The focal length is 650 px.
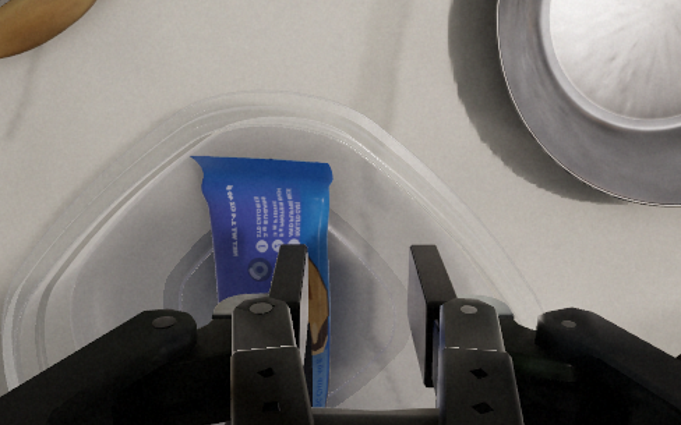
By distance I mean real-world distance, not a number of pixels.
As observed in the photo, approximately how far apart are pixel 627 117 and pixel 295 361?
0.188m

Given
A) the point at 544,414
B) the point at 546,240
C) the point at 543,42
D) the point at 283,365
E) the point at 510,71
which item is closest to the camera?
the point at 283,365

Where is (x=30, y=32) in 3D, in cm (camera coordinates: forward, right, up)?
(23.1, -11.2, 6.5)

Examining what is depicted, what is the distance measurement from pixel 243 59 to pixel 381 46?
0.168 ft

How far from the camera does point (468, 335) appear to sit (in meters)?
0.122

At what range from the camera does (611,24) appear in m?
0.232

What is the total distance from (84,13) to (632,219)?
222 millimetres

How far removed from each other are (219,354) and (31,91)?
6.53 inches

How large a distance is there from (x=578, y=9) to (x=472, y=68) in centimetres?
4.2

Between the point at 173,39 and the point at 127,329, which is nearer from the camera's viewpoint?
the point at 127,329

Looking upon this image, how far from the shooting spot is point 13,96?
0.796ft

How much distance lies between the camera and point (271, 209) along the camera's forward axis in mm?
239

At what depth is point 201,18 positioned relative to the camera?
234 millimetres

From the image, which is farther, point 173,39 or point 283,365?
point 173,39

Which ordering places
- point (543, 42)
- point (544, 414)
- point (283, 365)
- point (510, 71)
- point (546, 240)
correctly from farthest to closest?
point (546, 240), point (543, 42), point (510, 71), point (544, 414), point (283, 365)

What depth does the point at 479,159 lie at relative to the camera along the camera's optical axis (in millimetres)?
249

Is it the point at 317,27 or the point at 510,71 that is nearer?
the point at 510,71

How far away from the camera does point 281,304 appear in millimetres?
133

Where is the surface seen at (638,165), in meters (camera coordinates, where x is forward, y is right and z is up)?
(0.233, 0.107, 0.017)

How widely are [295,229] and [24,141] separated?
0.110m

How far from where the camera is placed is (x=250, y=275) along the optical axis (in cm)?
24.6

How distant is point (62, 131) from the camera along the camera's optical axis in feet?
0.808

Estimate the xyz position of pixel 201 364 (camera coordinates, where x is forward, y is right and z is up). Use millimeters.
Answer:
(125, -27, -29)
